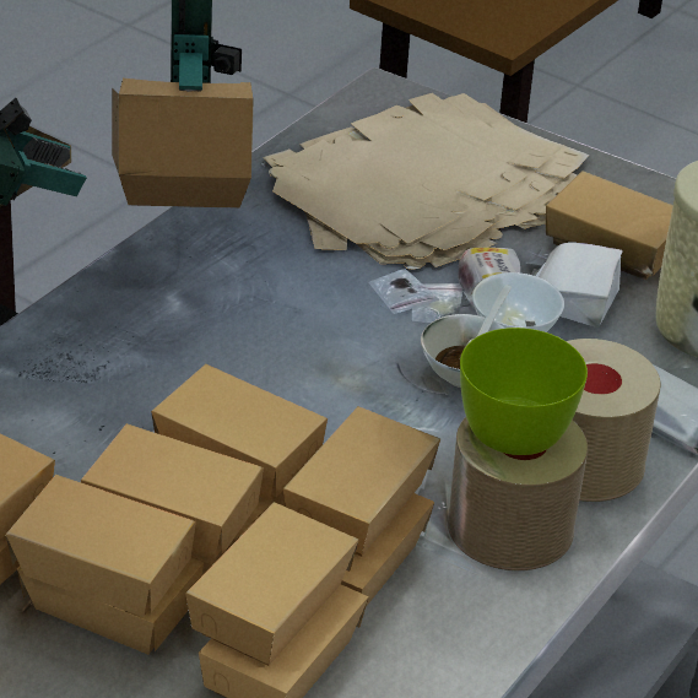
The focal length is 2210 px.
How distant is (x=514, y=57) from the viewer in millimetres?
3496

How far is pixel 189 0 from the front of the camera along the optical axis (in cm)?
238.9

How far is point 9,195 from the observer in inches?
86.29

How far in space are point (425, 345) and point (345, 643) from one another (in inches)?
16.79

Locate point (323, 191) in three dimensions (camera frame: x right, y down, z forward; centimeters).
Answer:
(-3.0, -18.6, 262.2)

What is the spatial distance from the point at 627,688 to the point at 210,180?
0.884 meters

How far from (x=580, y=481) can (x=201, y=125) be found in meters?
0.574

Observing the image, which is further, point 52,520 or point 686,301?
point 686,301

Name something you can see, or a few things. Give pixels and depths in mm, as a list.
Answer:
- flat cardboard boxes (404,152): 2703 mm
- brown ribbed cylinder (545,528): 2112 mm
- carton (280,601): 1933 mm

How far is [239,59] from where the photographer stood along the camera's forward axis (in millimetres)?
2426

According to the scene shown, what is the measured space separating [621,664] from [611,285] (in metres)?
0.600

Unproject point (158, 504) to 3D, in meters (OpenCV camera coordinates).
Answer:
(-0.174, 0.142, 2.023)

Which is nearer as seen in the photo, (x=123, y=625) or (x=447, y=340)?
(x=123, y=625)

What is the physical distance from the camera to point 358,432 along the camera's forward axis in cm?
212.1

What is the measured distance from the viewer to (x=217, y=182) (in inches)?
93.87

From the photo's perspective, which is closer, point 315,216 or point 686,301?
point 686,301

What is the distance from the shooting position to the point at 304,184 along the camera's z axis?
8.628 ft

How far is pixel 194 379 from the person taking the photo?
2170 mm
